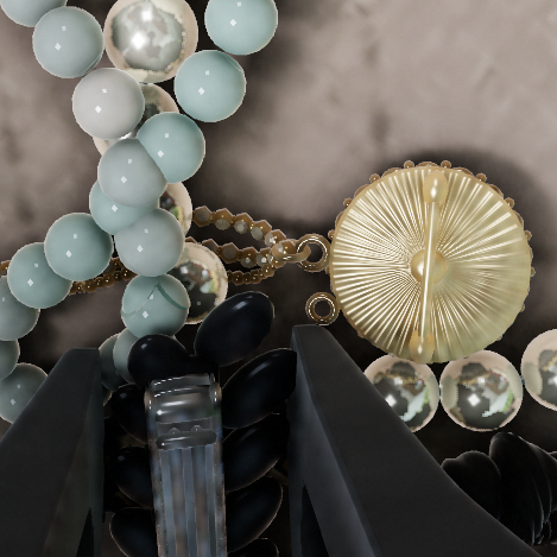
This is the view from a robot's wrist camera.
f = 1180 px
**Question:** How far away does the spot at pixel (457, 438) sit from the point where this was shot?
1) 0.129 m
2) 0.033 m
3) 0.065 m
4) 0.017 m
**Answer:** 1) 0.129 m

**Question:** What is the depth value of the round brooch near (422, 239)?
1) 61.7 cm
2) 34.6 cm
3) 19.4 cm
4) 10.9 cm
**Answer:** 4) 10.9 cm

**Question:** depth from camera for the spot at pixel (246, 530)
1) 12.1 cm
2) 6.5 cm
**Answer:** 1) 12.1 cm

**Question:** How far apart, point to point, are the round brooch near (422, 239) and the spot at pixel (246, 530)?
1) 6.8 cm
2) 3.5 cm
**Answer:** 2) 3.5 cm

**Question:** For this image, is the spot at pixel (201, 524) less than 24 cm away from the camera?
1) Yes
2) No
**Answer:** 1) Yes

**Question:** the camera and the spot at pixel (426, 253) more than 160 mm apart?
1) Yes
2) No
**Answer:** 2) No

